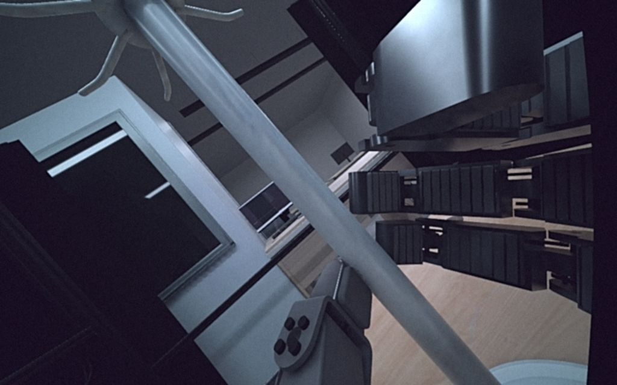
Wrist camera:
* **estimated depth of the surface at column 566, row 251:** 8 centimeters.
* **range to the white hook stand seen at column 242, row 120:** 8 centimeters.
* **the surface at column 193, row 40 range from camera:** 8 centimeters.
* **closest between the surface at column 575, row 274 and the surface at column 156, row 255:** The surface at column 575, row 274.
